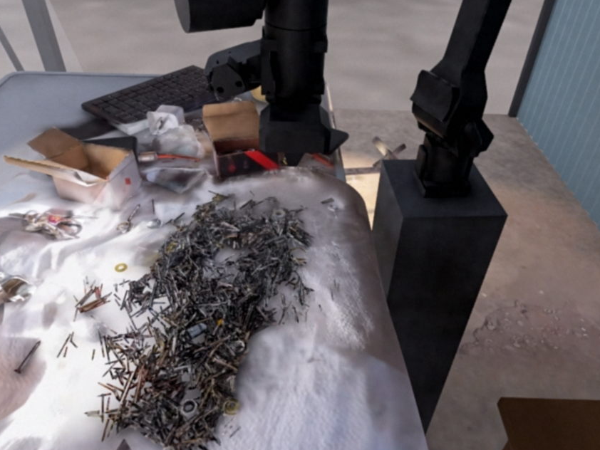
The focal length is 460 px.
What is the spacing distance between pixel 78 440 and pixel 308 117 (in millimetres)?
315

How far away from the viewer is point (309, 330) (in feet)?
1.473

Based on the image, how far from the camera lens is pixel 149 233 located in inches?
21.79

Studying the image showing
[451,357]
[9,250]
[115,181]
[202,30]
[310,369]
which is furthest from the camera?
[451,357]

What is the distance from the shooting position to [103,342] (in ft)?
1.430

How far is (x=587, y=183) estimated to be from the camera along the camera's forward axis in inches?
79.33

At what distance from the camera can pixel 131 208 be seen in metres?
0.589

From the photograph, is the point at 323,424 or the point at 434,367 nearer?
the point at 323,424

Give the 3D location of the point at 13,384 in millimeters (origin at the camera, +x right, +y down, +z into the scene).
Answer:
(-243, 135, 403)

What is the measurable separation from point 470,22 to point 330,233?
284mm

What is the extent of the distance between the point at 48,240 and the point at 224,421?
0.307 m

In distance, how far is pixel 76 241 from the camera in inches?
21.14

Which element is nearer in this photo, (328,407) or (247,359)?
(328,407)

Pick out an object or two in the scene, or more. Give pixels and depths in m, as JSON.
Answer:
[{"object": "red-black box", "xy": [230, 136], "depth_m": 0.677}, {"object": "open cardboard box", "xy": [61, 152], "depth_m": 0.585}]

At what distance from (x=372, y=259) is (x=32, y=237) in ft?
1.267

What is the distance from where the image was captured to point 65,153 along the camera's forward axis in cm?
59.0

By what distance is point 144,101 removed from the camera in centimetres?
79.9

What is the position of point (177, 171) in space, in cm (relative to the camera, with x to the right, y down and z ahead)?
(-17.0, -7.4, 63.6)
